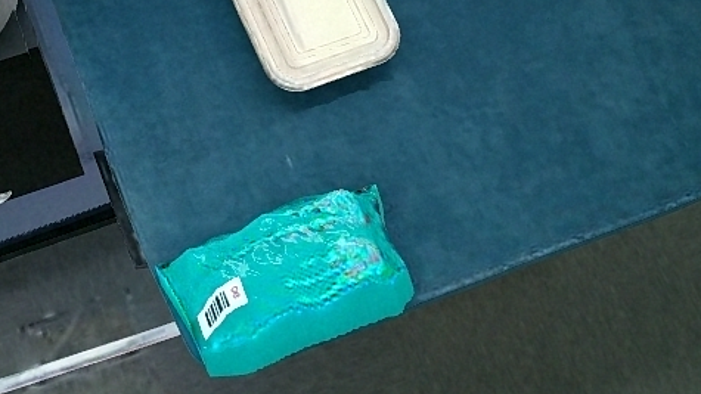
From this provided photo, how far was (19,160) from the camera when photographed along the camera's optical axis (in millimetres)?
1225

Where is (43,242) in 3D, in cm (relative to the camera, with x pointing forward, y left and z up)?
(155.7, 44.0, -6.6)

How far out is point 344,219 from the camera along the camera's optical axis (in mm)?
933

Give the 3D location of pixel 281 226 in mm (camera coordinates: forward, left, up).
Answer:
(917, 58, -25)

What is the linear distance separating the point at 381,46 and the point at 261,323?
27.6 centimetres

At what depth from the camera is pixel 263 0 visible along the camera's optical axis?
99.9cm

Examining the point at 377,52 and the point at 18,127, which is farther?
the point at 18,127

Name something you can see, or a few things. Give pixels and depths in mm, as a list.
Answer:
- teal wipes pack (322, 289): 920 mm

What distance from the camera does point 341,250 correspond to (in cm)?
92.1

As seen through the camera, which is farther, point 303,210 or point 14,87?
point 14,87

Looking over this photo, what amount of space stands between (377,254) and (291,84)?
0.562ft

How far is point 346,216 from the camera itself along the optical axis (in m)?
0.935

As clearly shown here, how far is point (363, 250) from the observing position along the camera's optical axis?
92.3cm

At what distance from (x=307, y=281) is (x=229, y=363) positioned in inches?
3.77

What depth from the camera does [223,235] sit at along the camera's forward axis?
94.7cm

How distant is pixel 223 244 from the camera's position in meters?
0.918

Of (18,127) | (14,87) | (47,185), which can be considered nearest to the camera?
(14,87)

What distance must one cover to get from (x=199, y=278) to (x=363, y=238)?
14.2 centimetres
